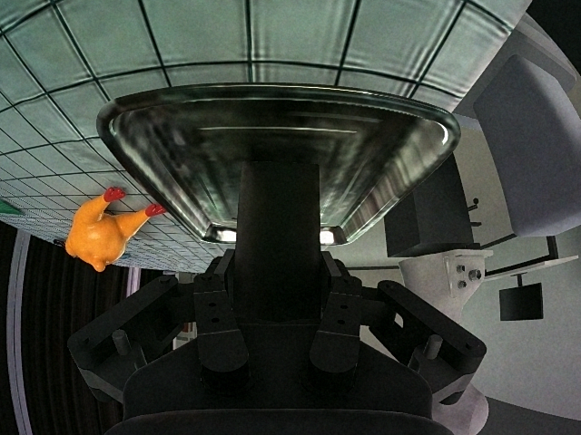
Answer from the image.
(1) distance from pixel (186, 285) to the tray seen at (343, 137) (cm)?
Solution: About 11.4 cm
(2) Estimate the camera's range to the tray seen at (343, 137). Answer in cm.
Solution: About 14.1 cm
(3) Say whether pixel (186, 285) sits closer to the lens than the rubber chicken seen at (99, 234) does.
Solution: Yes
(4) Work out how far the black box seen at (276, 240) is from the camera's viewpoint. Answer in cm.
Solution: About 14.0 cm
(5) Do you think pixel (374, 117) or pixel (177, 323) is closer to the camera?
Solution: Pixel (177, 323)
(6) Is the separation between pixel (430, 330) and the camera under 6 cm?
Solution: No
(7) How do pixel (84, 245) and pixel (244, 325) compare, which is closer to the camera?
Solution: Pixel (244, 325)
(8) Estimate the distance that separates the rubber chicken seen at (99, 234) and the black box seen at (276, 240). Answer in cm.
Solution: About 22.0 cm
